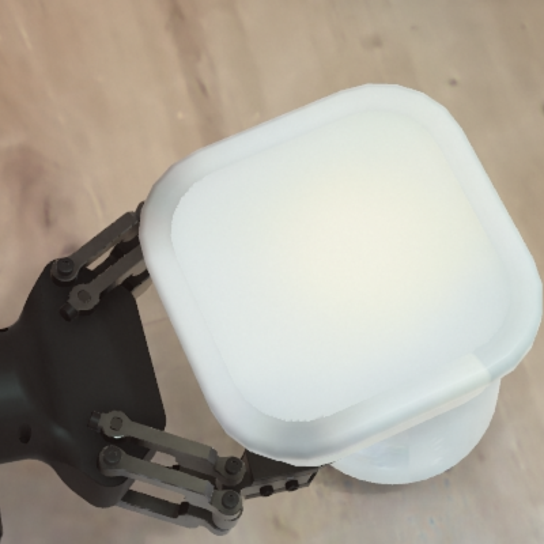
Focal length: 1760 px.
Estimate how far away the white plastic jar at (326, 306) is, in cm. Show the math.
True span: about 12.1 cm
Edges: (191, 368), (513, 223)
Span in pixels = sqrt((513 - 191)^2 + (368 - 223)^2) = 353 px
Distance from the camera = focal length * true span / span in pixels = 1760 * 12.1 / 353 = 60.3 cm
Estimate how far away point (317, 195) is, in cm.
61.4
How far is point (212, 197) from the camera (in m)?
0.614
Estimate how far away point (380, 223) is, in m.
0.609
